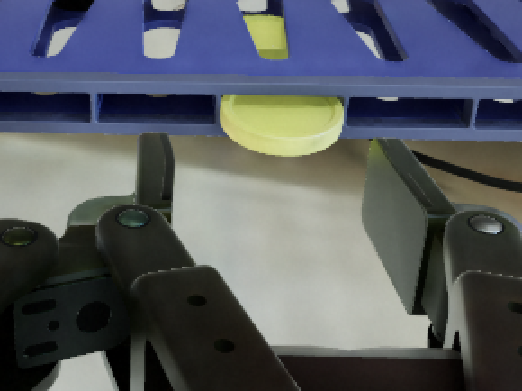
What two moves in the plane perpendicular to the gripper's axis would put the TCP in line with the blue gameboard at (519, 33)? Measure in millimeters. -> Shift 92 millimeters right and 11 millimeters up.
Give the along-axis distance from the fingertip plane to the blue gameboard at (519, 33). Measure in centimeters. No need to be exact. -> About 8 centimeters along the axis.
